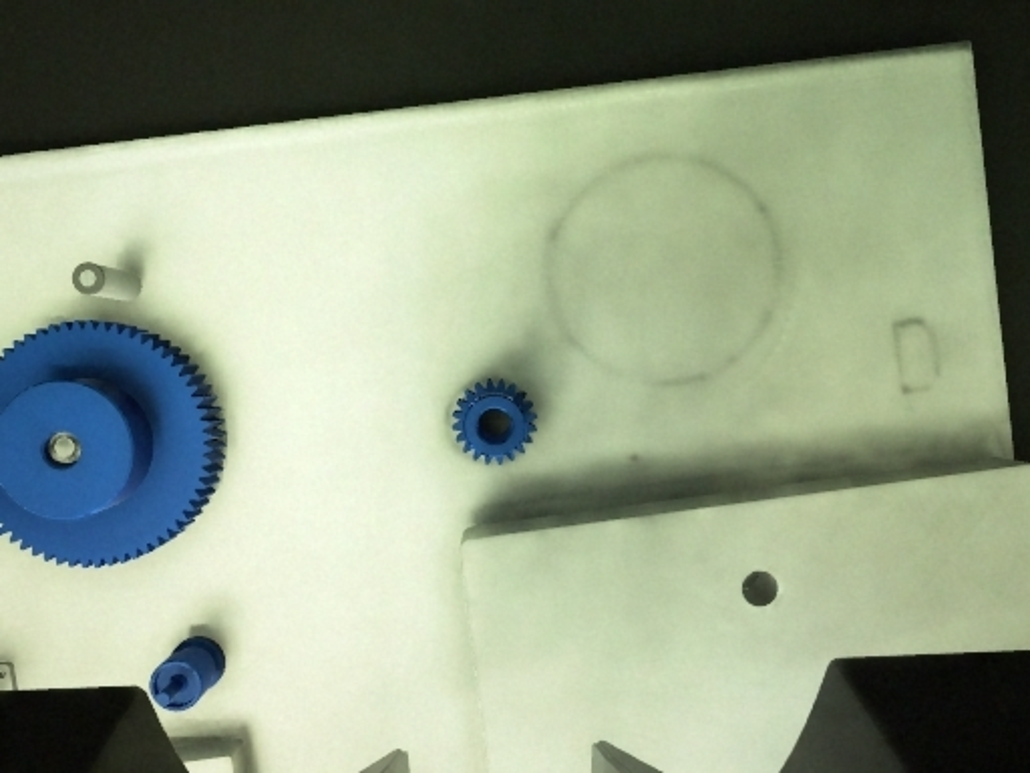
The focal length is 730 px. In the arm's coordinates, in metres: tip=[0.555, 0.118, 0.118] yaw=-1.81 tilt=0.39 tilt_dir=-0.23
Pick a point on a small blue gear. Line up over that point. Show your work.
Small blue gear: at (497, 445)
Going straight down, the gripper lands at: (499, 685)
Error right in the picture ≈ 0.001 m
Error up in the picture ≈ 0.062 m
Picture right, in the arm's axes = (cos(yaw), sin(yaw)) = (cos(-1.81), sin(-1.81)) = (-0.237, -0.972)
Picture up, in the arm's axes = (-sin(yaw), cos(yaw)) = (0.972, -0.237)
Move = error right × picture right + error up × picture up = 0.001 × (-0.237, -0.972) + 0.062 × (0.972, -0.237) = (0.060, -0.016) m
New position = tip + move = (0.555, 0.118) + (0.060, -0.016) = (0.615, 0.102) m
Length of the move = √(0.060² + (-0.016)²) = 0.062 m
Lined up already (within 0.02 m)? 0.062 ≥ 0.02, so no
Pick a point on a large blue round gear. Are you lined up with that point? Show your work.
Large blue round gear: at (141, 397)
Going straight down, the gripper lands at: (499, 685)
Error right in the picture ≈ -0.087 m
Error up in the picture ≈ 0.075 m
Picture right, in the arm's axes = (cos(yaw), sin(yaw)) = (cos(-1.81), sin(-1.81)) = (-0.237, -0.972)
Picture up, in the arm's axes = (-sin(yaw), cos(yaw)) = (0.972, -0.237)
Move = error right × picture right + error up × picture up = -0.087 × (-0.237, -0.972) + 0.075 × (0.972, -0.237) = (0.094, 0.067) m
New position = tip + move = (0.555, 0.118) + (0.094, 0.067) = (0.649, 0.185) m
Length of the move = √(0.094² + 0.067²) = 0.115 m
Lined up (within 0.02 m)? 0.115 ≥ 0.02, so no
